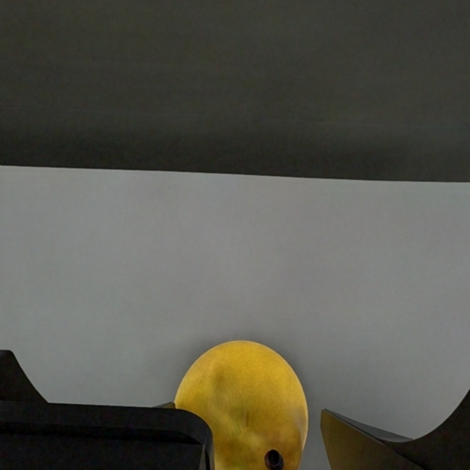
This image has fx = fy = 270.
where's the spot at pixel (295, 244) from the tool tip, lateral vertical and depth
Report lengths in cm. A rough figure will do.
right: 4 centimeters, then up: 6 centimeters, then forward: 11 centimeters
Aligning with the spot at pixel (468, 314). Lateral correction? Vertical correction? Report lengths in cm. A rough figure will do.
right: 17 centimeters, then up: 1 centimeter
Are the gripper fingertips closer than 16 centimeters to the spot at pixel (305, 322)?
yep
